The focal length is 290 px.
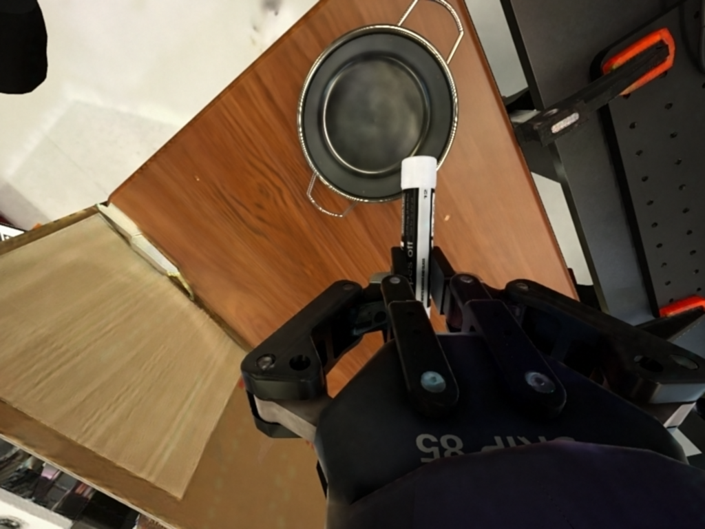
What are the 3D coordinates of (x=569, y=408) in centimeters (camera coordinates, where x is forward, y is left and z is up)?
(7.2, -5.3, -3.5)

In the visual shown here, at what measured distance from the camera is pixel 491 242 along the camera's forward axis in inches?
11.13

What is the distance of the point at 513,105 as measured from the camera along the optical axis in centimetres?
28.8

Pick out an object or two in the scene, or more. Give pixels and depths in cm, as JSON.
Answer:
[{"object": "silver metal container", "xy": [373, 108], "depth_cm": 23.1}]

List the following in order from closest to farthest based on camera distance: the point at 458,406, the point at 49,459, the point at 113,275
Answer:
the point at 458,406
the point at 49,459
the point at 113,275

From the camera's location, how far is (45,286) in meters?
0.226

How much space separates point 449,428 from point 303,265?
250 mm

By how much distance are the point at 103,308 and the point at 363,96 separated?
27.9 centimetres

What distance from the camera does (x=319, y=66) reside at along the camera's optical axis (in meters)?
0.166

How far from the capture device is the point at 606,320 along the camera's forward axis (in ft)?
0.319

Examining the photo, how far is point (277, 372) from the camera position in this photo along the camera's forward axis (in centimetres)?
8.1

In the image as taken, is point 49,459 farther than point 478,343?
Yes

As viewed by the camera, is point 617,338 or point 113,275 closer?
point 617,338

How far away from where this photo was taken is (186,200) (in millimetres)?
277

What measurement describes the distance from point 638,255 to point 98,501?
6.108ft

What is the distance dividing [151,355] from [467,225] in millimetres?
314

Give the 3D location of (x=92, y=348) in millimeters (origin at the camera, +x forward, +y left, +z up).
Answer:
(233, 206, -67)

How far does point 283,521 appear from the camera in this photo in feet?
0.993
